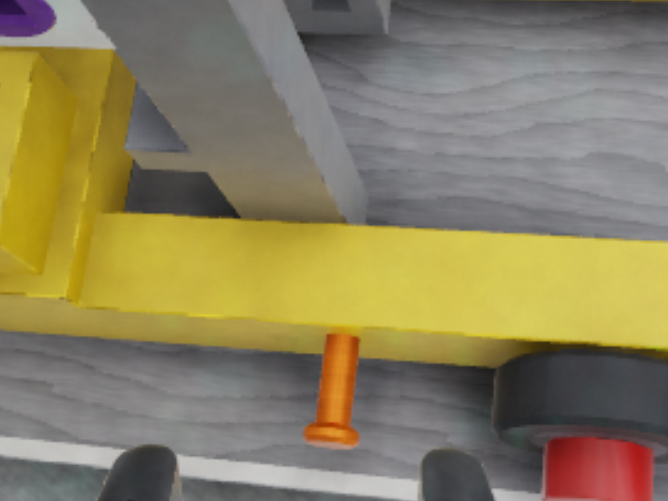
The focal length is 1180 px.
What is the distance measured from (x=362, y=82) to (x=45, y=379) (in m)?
0.072

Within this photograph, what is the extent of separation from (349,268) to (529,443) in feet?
0.118

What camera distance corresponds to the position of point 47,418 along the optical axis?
0.191m

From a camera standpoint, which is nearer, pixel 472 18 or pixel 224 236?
pixel 224 236

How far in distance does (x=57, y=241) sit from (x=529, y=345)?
6.8cm

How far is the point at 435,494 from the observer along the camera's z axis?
110mm

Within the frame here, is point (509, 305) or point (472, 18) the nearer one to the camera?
point (509, 305)

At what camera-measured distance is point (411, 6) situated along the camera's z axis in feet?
0.675

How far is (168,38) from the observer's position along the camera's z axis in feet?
0.392

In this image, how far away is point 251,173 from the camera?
154 mm

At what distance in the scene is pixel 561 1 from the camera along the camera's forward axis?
20.2 cm

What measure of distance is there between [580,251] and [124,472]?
0.076 metres

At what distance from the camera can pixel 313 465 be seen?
0.184 meters

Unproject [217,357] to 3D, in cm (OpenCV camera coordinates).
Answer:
(-1.9, 1.7, 19.1)

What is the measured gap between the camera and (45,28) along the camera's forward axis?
120mm

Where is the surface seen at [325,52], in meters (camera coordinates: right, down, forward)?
(-0.001, -0.034, 0.205)

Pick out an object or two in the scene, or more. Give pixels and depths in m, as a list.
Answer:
- wheel (607, 418): 0.150 m
